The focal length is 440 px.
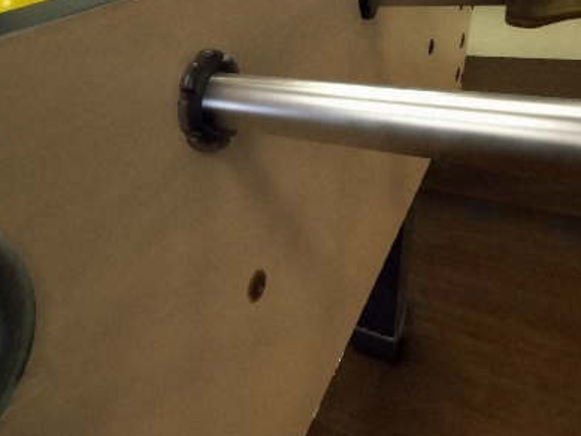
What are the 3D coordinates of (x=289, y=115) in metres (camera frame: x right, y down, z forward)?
(-0.001, -0.026, 0.109)

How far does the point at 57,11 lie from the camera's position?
8.4 cm

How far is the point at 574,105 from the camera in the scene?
8.8 cm

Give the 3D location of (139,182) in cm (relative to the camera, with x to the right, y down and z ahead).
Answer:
(-3.9, -0.9, 10.8)

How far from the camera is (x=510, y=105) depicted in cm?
9.1

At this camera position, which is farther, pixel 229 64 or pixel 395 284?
pixel 395 284

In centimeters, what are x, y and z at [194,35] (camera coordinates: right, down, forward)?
(-2.6, -5.0, 11.4)

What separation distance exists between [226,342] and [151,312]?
0.175 ft

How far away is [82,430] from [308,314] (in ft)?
0.525

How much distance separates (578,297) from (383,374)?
51.4cm

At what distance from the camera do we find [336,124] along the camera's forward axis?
10.4cm

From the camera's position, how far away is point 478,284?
115.4 centimetres

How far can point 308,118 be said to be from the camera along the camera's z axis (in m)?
0.107

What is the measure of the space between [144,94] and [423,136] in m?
0.065

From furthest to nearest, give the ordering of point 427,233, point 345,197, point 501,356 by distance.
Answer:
point 427,233, point 501,356, point 345,197

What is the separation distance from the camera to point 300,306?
242 millimetres

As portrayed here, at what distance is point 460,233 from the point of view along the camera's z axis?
1.310 metres

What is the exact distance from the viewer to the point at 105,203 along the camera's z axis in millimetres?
99

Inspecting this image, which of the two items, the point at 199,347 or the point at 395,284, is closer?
the point at 199,347

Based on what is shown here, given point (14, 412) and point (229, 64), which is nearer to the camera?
point (14, 412)

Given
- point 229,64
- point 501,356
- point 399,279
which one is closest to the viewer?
point 229,64

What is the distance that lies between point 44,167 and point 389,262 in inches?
31.41

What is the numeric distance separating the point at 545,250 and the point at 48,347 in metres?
1.352
